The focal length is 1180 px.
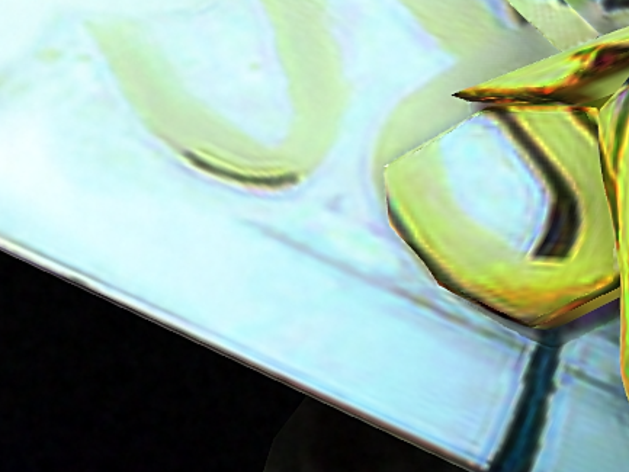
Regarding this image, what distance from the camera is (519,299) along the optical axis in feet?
0.762

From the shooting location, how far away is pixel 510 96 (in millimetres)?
236

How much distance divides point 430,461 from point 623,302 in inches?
6.67

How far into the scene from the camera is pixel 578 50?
0.233 metres

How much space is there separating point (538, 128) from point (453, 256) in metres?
0.031

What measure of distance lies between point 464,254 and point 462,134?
0.081 ft

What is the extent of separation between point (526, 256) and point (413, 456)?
16.3 cm

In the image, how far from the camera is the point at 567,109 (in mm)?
241

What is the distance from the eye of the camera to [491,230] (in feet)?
0.796

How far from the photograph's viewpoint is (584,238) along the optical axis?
238 millimetres

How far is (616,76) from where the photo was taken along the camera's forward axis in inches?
9.23

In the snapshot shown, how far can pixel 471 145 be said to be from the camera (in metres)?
0.243

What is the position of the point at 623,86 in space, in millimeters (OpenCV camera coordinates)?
(62, -30, 237)

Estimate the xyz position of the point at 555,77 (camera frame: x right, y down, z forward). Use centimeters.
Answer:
(4.7, -3.1, 22.9)

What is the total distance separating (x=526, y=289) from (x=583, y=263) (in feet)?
0.041

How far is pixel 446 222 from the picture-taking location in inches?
9.55

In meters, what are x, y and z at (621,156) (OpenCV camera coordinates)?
(0.060, -0.016, 0.230)
